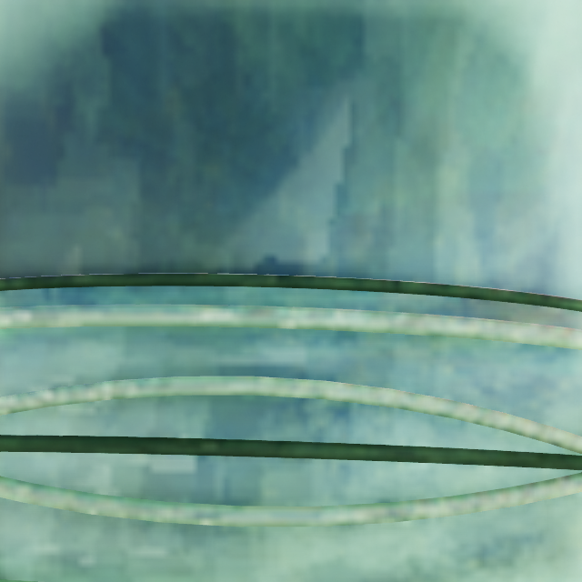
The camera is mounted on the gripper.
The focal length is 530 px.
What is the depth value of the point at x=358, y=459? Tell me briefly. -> I'd say 38 millimetres.
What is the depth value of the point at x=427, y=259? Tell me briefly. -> I'd say 45 millimetres.
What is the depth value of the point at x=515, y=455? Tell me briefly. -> I'd say 39 millimetres.
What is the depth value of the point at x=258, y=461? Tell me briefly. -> I'd say 37 millimetres.
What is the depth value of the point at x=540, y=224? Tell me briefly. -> I'd say 47 millimetres.
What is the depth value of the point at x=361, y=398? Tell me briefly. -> I'd say 38 millimetres.
